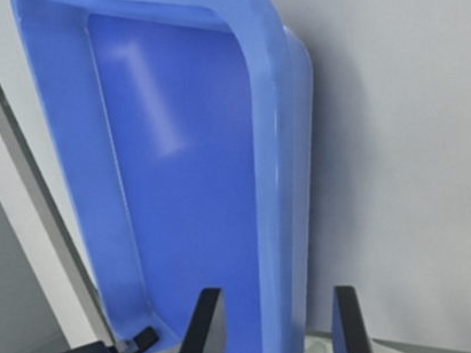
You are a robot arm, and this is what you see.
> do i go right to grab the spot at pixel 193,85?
No.
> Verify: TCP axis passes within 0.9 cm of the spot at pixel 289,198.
No.
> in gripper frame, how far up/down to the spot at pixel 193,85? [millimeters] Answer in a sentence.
The TCP, moving up or down in the tool frame to center on the spot at pixel 193,85, needs to go 52 mm up.
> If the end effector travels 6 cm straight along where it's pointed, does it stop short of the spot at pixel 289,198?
No.
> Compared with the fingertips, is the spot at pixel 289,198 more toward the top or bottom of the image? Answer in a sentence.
The spot at pixel 289,198 is nearer the top of the image than the fingertips.
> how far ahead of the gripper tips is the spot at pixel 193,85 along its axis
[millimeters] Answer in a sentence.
Along where the gripper points, the separation between its tips and the spot at pixel 193,85 is 150 mm.
